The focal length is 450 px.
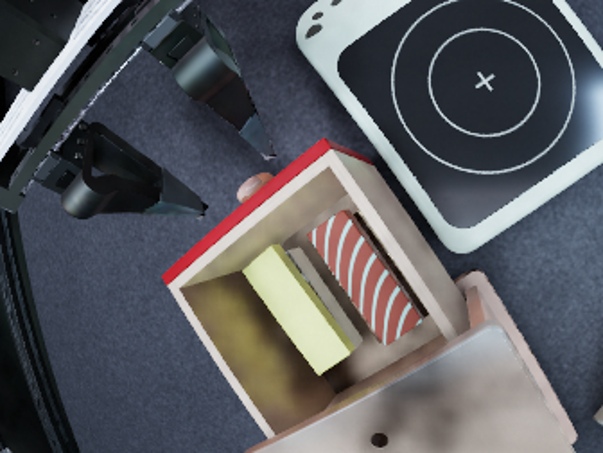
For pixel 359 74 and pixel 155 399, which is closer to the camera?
pixel 359 74

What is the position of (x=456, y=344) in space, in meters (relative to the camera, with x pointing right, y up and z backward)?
(0.063, -0.047, -0.168)

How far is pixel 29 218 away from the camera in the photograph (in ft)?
1.253

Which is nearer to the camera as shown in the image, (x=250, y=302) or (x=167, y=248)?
(x=250, y=302)

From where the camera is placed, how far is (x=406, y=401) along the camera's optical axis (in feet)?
0.580

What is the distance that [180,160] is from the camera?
0.320 meters

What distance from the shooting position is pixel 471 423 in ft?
0.554

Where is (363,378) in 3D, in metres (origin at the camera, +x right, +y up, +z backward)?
(0.040, -0.100, -0.281)

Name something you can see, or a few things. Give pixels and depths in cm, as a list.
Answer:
- white block (307, 268): 27.9 cm
- yellow block (289, 301): 26.0 cm

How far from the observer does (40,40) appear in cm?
14.4

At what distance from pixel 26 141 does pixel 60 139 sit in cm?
1.6

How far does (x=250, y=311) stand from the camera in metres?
0.271

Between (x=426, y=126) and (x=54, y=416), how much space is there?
1.500ft

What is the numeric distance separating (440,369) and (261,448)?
10.0 cm

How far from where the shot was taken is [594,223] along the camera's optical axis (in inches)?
9.37

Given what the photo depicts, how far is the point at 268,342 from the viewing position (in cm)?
26.5

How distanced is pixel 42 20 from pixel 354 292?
0.670 feet
